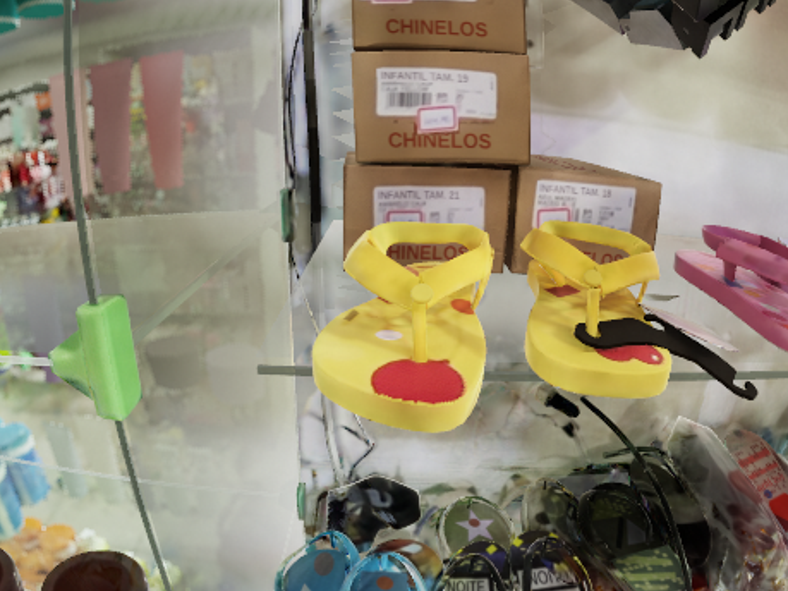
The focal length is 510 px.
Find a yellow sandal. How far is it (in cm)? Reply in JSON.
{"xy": [376, 371], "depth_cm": 15.1}
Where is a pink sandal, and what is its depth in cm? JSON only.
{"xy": [787, 268], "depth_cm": 18.0}
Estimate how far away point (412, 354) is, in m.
0.162
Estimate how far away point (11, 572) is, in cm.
33.1
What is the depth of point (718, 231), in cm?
25.7
